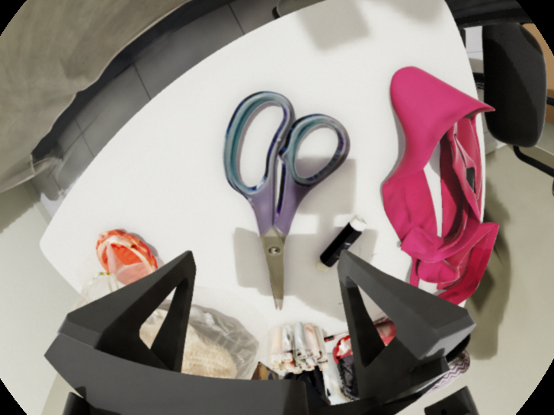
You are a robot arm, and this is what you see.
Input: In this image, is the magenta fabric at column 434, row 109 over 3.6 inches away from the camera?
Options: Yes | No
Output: Yes
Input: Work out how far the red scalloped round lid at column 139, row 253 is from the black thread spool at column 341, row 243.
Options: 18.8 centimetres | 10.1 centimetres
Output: 18.8 centimetres
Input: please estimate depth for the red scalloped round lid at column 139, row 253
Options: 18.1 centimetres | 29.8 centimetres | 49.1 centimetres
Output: 18.1 centimetres
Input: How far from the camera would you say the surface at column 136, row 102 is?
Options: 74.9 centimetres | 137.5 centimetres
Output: 74.9 centimetres
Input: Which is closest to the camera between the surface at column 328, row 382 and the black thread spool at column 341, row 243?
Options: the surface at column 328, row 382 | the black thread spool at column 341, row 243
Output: the black thread spool at column 341, row 243
